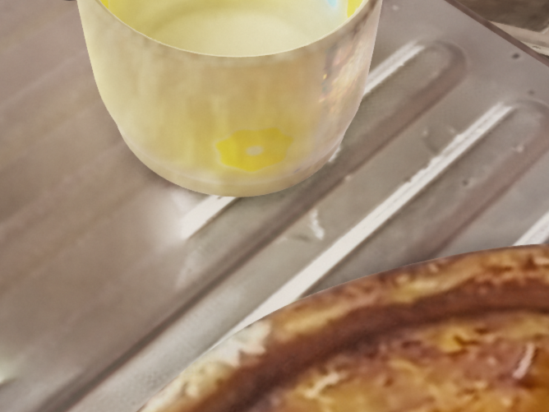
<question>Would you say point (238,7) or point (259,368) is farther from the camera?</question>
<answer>point (238,7)</answer>
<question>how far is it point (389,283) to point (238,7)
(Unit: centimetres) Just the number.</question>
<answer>9.7</answer>
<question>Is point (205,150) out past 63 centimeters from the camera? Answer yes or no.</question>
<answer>no</answer>
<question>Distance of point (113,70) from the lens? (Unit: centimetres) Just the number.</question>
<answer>25.0</answer>
